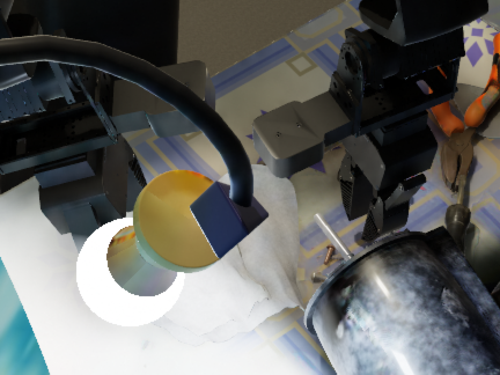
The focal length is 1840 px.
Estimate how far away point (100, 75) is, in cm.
136.5
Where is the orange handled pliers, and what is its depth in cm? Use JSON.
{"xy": [495, 88], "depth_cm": 178.3}
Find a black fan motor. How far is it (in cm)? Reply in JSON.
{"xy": [417, 318], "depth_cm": 149.2}
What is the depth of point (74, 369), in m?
1.58
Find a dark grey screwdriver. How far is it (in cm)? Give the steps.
Location: (458, 221)
Edges: (445, 212), (470, 216)
Span in the image = √((470 − 445)² + (216 − 212)²) = 25 px
Real span ≈ 2.3 cm
Distance = focal length × real span / span in the image = 1840 × 2.3 / 25 = 169.3 cm
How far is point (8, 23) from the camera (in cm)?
134.5
